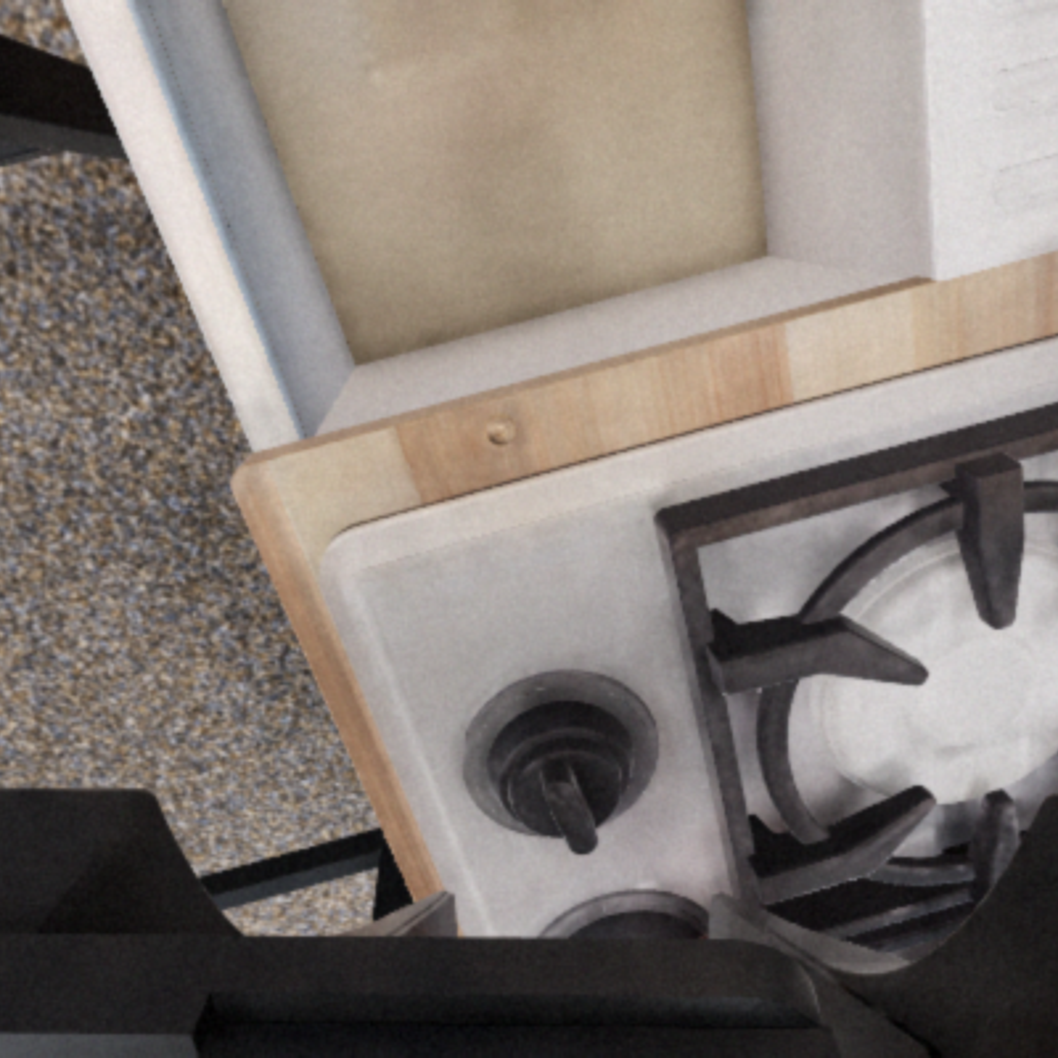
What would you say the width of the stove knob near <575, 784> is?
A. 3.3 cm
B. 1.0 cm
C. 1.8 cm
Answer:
A.
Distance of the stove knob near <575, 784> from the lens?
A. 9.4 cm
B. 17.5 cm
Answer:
B.
